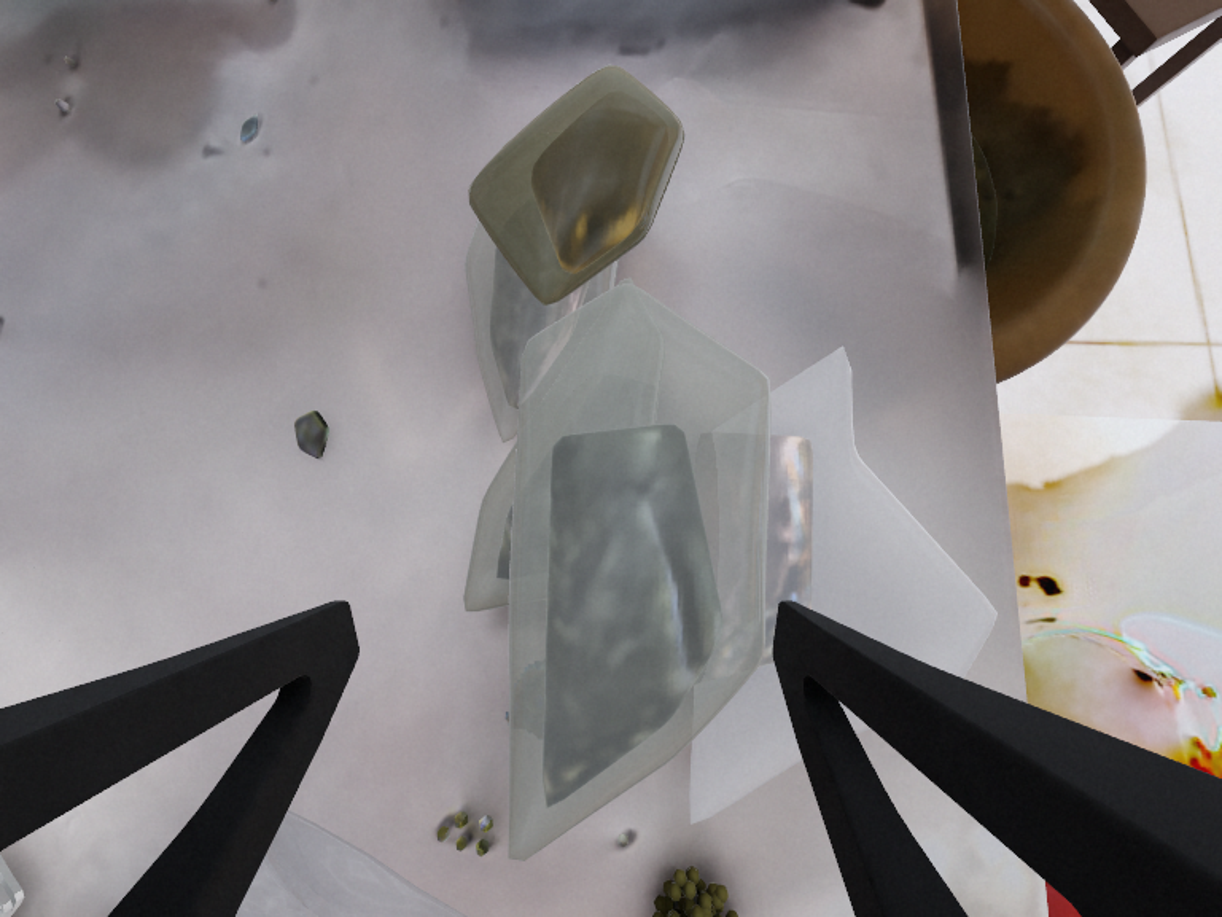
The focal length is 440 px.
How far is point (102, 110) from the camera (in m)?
0.21
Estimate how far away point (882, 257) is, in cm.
20.1
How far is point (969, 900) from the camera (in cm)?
16.2
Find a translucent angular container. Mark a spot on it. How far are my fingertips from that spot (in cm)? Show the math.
Where the fingertips would meet: pixel (564, 627), depth ≈ 9.5 cm
Translucent angular container: pixel (688, 527), depth ≈ 12.4 cm
Forward = object depth - fingertip depth = 12.4 - 9.5 = 2.9 cm
Right of the fingertips ≈ 3.1 cm
Down from the fingertips ≈ -1.6 cm
Distance = √(forward² + right² + down²) = √(2.9² + 3.1² + (-1.6)²) = 4.5 cm
